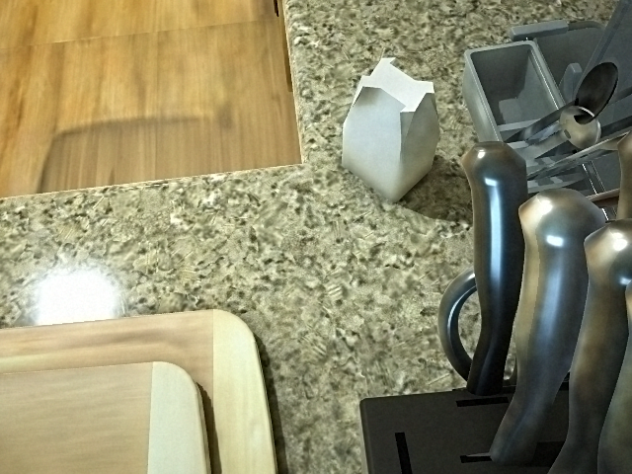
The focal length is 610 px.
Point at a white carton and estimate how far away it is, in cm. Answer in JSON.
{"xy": [390, 155], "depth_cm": 45.5}
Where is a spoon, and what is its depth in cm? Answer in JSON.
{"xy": [605, 82], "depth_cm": 31.8}
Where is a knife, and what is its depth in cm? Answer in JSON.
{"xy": [566, 232], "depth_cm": 16.5}
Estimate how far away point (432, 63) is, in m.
0.569
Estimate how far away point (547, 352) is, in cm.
19.4
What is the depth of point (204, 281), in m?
0.474
